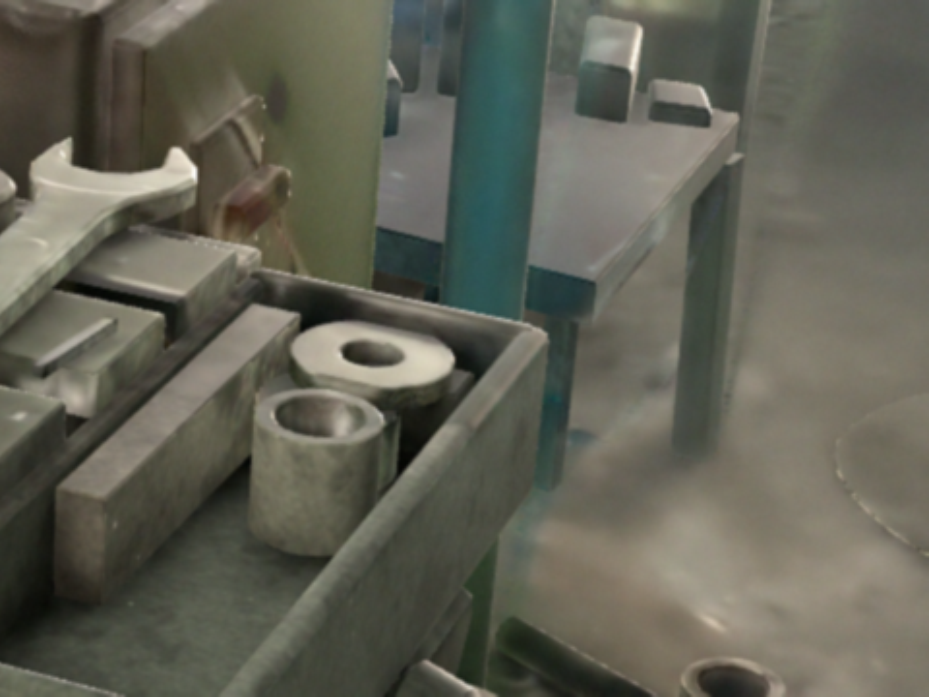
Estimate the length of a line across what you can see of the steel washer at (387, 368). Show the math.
Actual size ≈ 4.6 cm
Edges: (290, 348), (452, 382)
Size in pixels = sqrt((452 - 290)^2 + (382 - 348)^2) = 166 px
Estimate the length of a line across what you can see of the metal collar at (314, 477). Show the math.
Actual size ≈ 4.6 cm
Edges: (310, 555), (320, 389)
Size in pixels = sqrt((320 - 310)^2 + (555 - 389)^2) = 166 px
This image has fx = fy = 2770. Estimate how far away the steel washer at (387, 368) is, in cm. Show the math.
Distance from the camera = focal length * actual size / size in pixels = 2770 * 4.6 / 166 = 76.8 cm
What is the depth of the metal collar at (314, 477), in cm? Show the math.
Distance from the camera = focal length * actual size / size in pixels = 2770 * 4.6 / 166 = 76.8 cm
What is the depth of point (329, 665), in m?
0.639
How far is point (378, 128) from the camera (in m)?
1.430
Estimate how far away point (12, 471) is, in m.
0.673
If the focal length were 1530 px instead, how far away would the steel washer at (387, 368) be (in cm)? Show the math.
Distance from the camera = focal length * actual size / size in pixels = 1530 * 4.6 / 166 = 42.4 cm
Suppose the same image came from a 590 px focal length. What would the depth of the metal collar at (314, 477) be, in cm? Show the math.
Distance from the camera = focal length * actual size / size in pixels = 590 * 4.6 / 166 = 16.3 cm
